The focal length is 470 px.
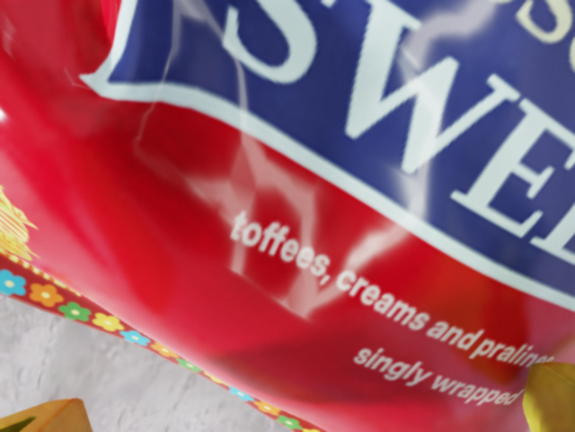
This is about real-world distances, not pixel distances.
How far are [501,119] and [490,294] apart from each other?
0.105 ft

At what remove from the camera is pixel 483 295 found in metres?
0.083

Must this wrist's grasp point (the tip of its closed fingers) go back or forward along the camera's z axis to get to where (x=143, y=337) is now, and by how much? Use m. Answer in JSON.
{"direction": "forward", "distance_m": 0.024}

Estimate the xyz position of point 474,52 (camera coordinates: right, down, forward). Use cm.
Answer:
(2.6, -2.2, 6.4)

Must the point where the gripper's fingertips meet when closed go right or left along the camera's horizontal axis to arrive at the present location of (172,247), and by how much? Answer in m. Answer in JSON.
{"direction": "left", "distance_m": 0.022}

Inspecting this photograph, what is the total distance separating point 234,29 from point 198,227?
2.9 cm

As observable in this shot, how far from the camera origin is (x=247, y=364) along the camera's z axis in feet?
0.296

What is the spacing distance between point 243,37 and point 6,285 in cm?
8.2

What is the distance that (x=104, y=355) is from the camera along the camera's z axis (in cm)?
16.2

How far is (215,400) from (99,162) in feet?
0.408

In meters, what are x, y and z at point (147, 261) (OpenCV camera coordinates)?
(-0.022, 0.007, 0.074)

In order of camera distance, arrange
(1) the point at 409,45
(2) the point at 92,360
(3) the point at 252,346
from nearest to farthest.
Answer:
1. (1) the point at 409,45
2. (3) the point at 252,346
3. (2) the point at 92,360

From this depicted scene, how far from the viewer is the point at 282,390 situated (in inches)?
3.74

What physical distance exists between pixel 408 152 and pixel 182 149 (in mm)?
33

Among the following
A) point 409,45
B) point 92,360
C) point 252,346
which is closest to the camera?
point 409,45

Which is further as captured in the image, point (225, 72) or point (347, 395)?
point (347, 395)

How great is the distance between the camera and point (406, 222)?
0.249 feet

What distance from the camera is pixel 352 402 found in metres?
0.096

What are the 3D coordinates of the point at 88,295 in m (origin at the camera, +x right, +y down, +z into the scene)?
(-0.040, 0.016, 0.095)

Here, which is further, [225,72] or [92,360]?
[92,360]

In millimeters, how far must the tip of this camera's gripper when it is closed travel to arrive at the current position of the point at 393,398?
18

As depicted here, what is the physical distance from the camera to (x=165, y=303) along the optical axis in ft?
0.263

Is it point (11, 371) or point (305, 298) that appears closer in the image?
point (305, 298)

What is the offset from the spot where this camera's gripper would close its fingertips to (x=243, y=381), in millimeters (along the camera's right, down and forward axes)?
(-13, -3, 3)

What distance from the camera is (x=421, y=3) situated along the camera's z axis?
0.199 ft

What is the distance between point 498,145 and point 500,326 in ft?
0.119

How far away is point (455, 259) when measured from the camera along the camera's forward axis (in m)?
0.079
